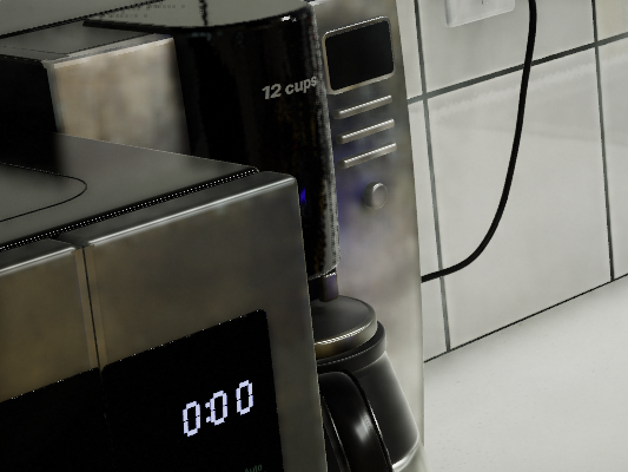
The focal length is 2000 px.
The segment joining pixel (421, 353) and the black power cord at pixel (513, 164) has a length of 39 cm.
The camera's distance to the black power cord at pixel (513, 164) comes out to 144 cm.
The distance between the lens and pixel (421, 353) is 107 cm.
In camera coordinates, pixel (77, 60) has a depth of 89 cm.
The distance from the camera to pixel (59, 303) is 70 cm.
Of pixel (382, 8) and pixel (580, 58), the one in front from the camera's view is pixel (382, 8).
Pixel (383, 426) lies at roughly 96 cm from the camera.
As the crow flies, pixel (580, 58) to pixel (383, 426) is 71 cm.
